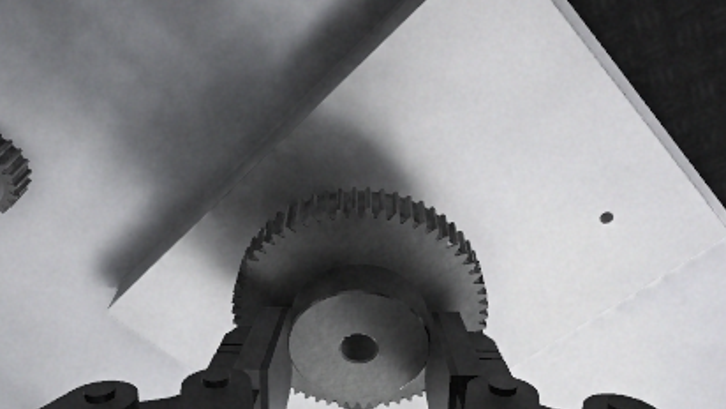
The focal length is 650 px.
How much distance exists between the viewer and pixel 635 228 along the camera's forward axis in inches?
7.10

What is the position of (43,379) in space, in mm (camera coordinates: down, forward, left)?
(64, 228, 117)

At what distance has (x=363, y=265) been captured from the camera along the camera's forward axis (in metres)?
0.15

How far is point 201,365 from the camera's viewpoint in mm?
206

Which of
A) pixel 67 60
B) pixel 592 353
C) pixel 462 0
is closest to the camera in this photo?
pixel 462 0

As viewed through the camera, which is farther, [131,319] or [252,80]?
[131,319]

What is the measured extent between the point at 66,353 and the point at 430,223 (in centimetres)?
14.9

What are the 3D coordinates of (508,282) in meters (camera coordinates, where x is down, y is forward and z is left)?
(0.023, 0.190, -0.042)

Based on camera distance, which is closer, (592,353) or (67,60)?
(67,60)

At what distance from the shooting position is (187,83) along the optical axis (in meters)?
0.17

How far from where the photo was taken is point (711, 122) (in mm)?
187

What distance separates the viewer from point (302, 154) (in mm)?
170

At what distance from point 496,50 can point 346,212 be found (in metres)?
0.05

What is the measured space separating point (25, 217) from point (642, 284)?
0.606 ft

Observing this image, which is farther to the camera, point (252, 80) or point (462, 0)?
point (252, 80)

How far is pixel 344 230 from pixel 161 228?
78 mm

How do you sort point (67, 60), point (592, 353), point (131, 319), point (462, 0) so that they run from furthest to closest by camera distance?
1. point (592, 353)
2. point (131, 319)
3. point (67, 60)
4. point (462, 0)

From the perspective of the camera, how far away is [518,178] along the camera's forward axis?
0.17 m

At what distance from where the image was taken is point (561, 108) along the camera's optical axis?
16.4 centimetres

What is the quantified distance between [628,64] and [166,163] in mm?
129

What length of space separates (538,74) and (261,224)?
81 millimetres

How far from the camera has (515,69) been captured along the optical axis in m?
0.16

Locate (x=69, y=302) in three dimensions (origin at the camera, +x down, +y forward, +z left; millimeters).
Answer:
(33, 211, 98)
